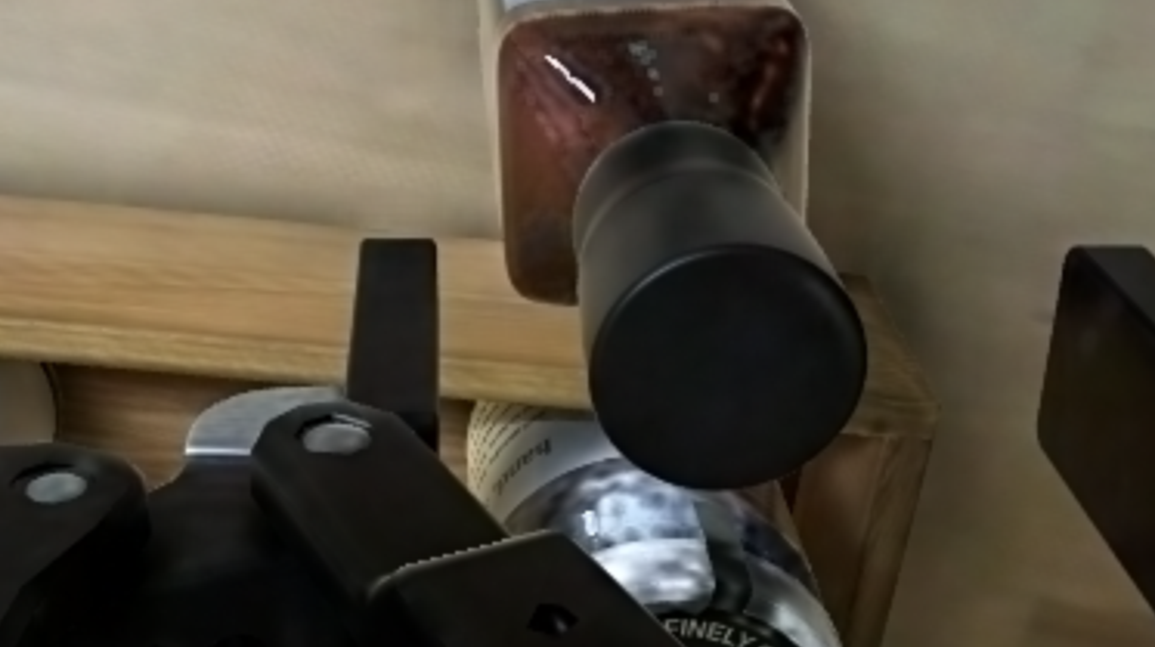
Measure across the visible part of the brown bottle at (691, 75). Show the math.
Physical span ≈ 4.3 cm
Edge pixels: (483, 95), (811, 65)
Span in the image = sqrt((811 - 483)^2 + (95 - 65)^2) = 329 px
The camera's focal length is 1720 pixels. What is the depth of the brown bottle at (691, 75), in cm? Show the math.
Distance from the camera = focal length * physical span / span in the image = 1720 * 4.3 / 329 = 22.5 cm
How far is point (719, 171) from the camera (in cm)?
17.9
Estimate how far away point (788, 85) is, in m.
0.206
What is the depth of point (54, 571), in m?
0.104
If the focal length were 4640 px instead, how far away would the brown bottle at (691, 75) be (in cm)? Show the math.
Distance from the camera = focal length * physical span / span in the image = 4640 * 4.3 / 329 = 60.6 cm
